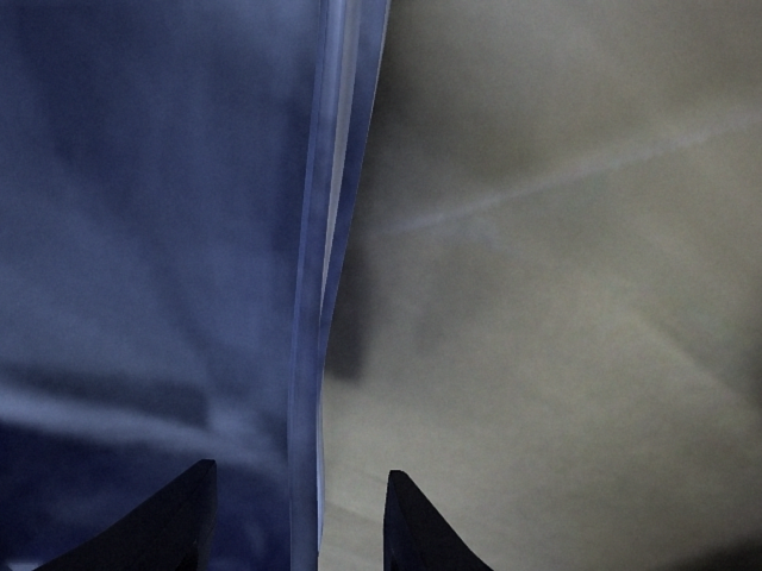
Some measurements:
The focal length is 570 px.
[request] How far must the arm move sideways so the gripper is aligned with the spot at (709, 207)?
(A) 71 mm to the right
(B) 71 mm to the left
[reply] (A)
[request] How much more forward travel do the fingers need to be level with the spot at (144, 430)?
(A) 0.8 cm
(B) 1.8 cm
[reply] (B)
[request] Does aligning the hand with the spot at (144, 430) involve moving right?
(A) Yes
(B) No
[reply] (B)
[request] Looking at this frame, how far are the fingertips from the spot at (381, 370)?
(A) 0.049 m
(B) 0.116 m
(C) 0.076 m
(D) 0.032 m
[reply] (D)
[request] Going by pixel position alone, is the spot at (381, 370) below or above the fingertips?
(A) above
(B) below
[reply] (A)
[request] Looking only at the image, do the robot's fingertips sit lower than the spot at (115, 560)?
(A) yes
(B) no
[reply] (B)
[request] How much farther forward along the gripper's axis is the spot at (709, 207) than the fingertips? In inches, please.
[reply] 0.3 in
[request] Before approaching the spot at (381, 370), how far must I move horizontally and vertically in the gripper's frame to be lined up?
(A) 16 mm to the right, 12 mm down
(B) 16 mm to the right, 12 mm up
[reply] (B)
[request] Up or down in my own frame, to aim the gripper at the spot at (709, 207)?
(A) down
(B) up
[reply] (B)
